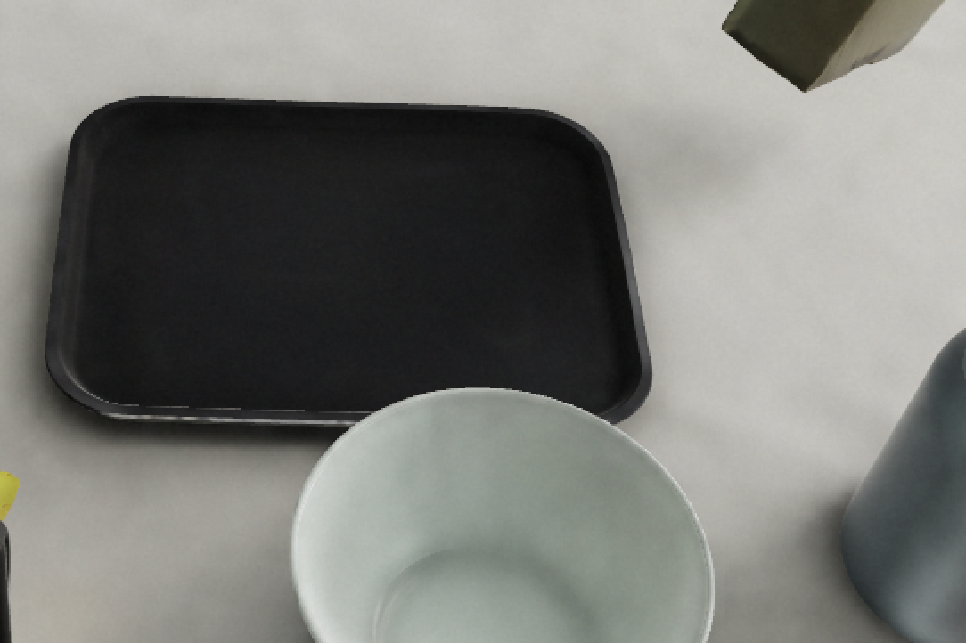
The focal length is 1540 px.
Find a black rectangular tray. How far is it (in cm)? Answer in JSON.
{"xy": [273, 266], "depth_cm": 55.8}
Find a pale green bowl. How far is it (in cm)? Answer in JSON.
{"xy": [457, 633], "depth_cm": 46.6}
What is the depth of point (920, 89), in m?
0.653
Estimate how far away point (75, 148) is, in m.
0.573
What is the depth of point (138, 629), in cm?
46.6
